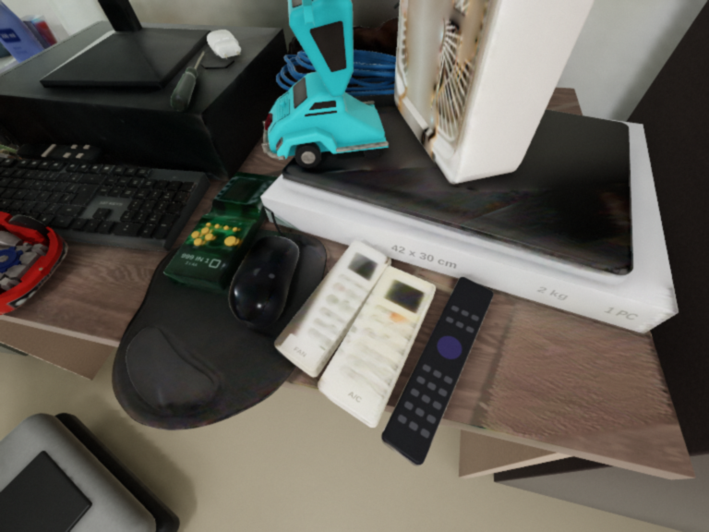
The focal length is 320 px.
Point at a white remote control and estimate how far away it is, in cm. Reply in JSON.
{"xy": [325, 319], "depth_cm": 31.1}
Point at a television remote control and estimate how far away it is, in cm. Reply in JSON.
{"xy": [439, 381], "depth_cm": 27.7}
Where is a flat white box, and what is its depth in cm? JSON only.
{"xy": [642, 308], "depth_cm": 28.7}
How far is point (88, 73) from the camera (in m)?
0.440
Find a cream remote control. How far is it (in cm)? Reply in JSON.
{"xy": [392, 310], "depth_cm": 31.5}
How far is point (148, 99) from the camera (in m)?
0.415
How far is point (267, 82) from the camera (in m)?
0.519
